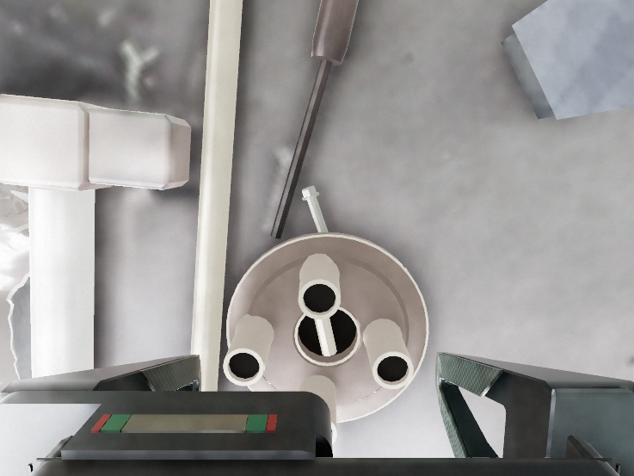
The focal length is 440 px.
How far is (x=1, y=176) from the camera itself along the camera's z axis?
0.560 feet

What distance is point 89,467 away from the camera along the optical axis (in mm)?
74

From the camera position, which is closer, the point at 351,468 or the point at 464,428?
the point at 351,468

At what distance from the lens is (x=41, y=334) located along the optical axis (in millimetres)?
188

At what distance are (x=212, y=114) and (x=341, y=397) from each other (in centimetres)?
14.0

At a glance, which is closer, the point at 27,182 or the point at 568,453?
the point at 568,453

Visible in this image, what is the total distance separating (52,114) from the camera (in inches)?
6.56

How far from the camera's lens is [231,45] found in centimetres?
18.1

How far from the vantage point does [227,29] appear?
0.179 metres

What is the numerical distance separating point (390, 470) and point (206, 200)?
14.2 centimetres

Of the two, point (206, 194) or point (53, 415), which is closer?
point (53, 415)

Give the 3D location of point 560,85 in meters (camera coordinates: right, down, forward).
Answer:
(0.092, -0.057, 0.167)

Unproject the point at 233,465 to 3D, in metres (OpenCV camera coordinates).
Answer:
(-0.014, 0.038, 0.074)

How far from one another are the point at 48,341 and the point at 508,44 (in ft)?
0.760

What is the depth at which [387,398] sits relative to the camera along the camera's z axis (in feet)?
0.703

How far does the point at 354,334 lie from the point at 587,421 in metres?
0.122

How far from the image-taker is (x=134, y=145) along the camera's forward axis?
17.0 cm
